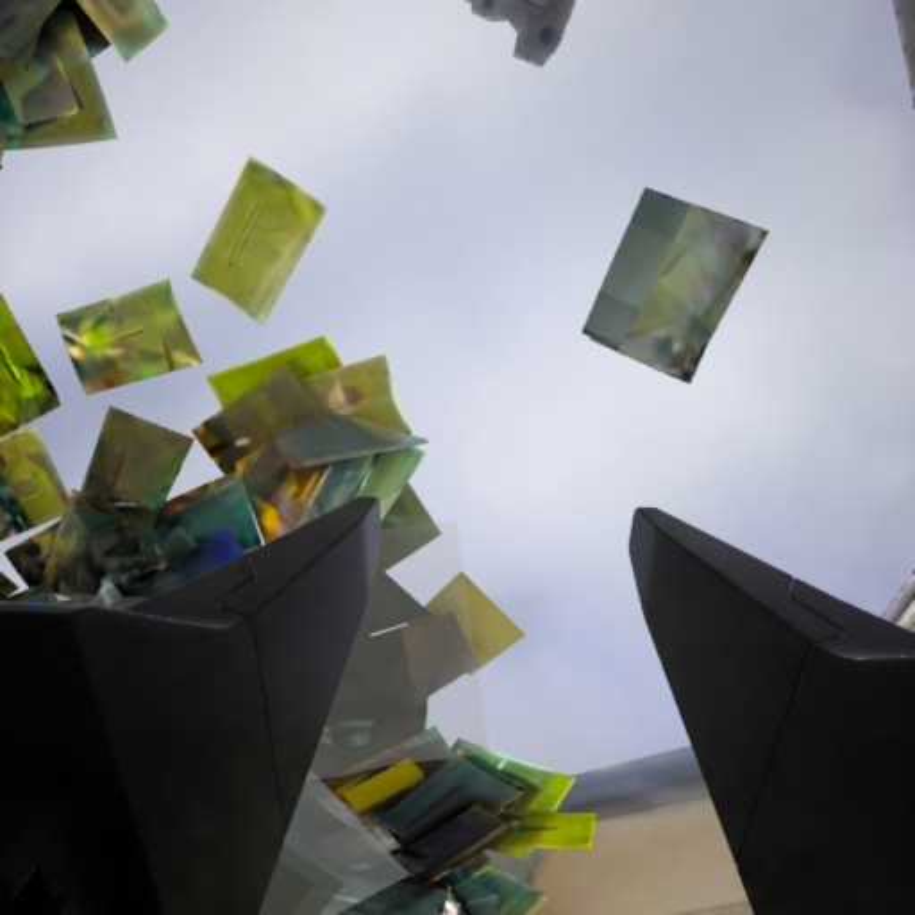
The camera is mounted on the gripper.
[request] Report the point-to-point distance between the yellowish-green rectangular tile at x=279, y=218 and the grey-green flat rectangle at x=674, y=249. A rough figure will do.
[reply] 12 cm.
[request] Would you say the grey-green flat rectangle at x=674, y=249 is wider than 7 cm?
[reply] No.
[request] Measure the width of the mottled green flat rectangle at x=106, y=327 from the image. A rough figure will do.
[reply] 3 cm.
